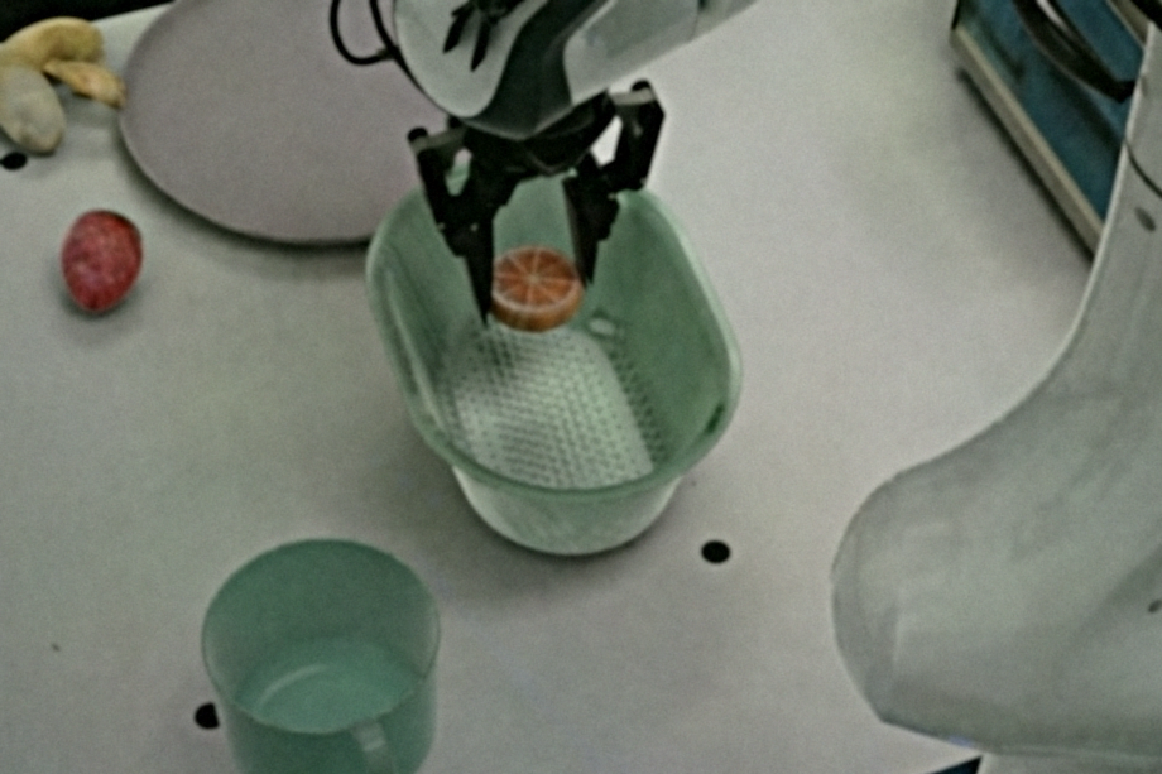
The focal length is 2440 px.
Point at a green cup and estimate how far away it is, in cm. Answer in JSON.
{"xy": [292, 629], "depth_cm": 129.6}
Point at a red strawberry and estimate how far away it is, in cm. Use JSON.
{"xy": [87, 259], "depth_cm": 143.9}
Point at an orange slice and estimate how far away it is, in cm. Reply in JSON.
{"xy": [532, 296], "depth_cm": 136.8}
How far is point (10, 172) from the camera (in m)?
1.54
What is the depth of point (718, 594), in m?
1.36
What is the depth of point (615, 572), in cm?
136.4
